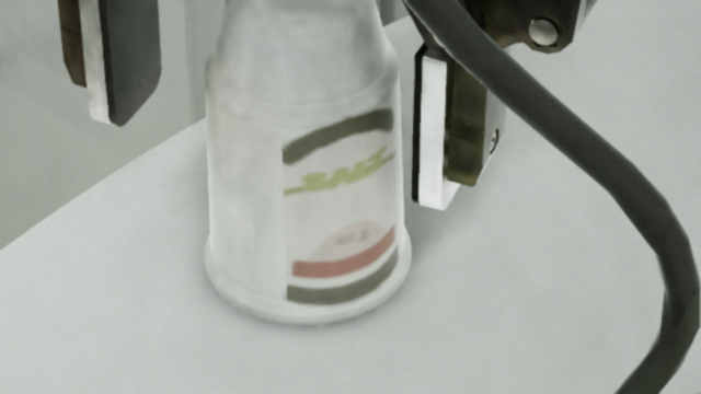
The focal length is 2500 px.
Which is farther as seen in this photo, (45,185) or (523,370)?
(45,185)

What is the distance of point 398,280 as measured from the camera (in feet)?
1.720

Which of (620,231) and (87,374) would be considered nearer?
(87,374)

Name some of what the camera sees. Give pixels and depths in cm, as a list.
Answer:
- white shaker (340, 104): 48.9 cm

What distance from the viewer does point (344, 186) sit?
500mm

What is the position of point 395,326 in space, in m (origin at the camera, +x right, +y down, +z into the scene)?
(0.009, 0.027, 0.517)

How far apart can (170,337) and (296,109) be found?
60 mm

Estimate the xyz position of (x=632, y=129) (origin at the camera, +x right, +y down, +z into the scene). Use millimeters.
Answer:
(64, -15, 570)

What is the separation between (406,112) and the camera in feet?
1.891

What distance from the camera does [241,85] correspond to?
19.32 inches

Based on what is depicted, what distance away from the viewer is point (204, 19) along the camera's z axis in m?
1.320

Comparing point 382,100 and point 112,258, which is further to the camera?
point 112,258

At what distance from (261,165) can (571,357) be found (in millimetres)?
75

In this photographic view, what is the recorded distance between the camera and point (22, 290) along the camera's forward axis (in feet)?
1.733

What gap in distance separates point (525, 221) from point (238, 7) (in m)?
0.093

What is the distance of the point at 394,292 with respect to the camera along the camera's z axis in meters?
0.526

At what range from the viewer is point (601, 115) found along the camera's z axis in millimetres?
574

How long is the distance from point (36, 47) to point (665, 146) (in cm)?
90.1
